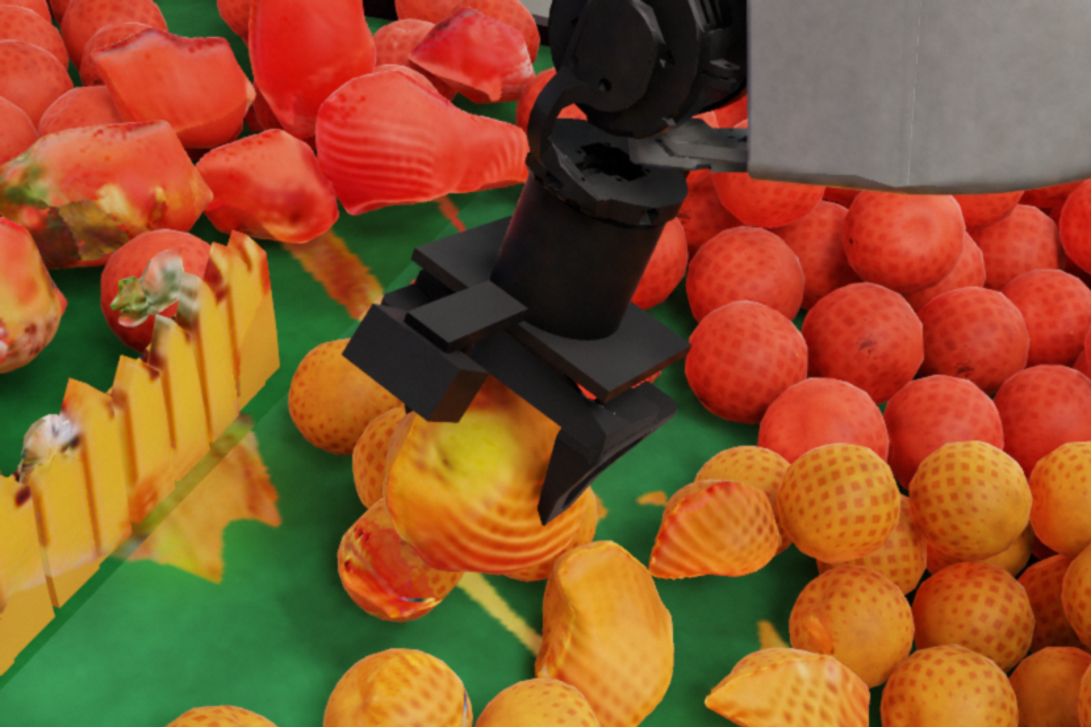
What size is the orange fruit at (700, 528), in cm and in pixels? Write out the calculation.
True span ~ 6.4 cm
Edges: (658, 531), (776, 524)
Span in the image = sqrt((776 - 658)**2 + (531 - 524)**2) = 118 px
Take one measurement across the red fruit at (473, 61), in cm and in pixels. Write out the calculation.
True span ~ 6.4 cm
Edges: (455, 89), (500, 22)
Span in the image = sqrt((500 - 455)**2 + (89 - 22)**2) = 81 px
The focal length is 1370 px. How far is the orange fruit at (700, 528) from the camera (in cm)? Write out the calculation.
Distance = focal length * true span / span in the image = 1370 * 6.4 / 118 = 74.3 cm
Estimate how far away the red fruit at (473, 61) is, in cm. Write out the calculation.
Distance = focal length * true span / span in the image = 1370 * 6.4 / 81 = 108.2 cm
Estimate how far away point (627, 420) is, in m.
0.557
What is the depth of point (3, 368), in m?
0.767
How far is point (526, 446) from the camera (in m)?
0.589
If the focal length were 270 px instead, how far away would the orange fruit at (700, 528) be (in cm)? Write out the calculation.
Distance = focal length * true span / span in the image = 270 * 6.4 / 118 = 14.6 cm
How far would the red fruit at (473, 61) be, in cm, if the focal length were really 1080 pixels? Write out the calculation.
Distance = focal length * true span / span in the image = 1080 * 6.4 / 81 = 85.3 cm
